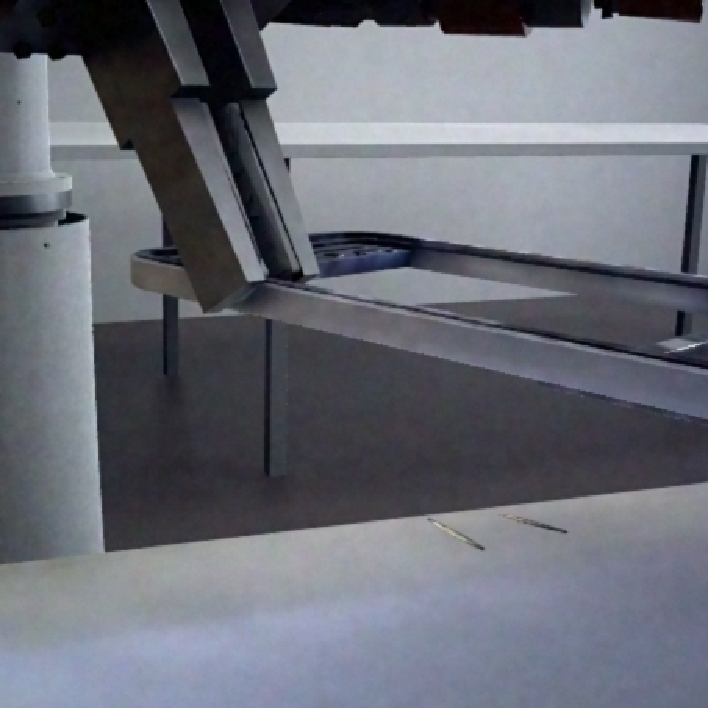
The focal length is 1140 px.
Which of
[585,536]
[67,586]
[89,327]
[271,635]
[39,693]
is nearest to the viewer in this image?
[39,693]

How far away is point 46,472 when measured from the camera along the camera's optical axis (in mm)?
915

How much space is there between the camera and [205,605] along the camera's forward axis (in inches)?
10.52

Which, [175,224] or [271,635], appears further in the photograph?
[271,635]

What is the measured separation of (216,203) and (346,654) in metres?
0.10

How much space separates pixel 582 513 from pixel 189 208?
0.17 metres

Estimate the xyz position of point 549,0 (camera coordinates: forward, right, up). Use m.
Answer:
(0.387, 0.066, 0.119)

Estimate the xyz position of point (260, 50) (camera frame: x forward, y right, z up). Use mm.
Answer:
(235, -19, 63)

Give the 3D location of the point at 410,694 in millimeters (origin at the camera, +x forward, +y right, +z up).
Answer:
(232, 11, -69)

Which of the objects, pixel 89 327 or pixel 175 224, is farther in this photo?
pixel 89 327

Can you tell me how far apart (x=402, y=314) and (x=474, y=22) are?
232mm

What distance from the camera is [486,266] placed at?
11.01 inches

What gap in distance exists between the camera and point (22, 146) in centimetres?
88.3

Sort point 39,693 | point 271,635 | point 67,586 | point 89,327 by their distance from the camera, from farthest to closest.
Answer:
point 89,327 > point 67,586 > point 271,635 > point 39,693

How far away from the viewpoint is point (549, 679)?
240mm

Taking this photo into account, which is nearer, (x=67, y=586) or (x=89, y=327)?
(x=67, y=586)

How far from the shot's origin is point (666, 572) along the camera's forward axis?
0.29 m

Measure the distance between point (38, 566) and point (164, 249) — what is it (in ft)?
0.29

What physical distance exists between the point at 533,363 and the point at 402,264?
11.8cm

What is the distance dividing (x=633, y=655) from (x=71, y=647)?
0.401ft

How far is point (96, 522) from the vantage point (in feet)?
3.21

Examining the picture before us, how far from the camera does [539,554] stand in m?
0.30

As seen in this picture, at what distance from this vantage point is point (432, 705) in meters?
0.23
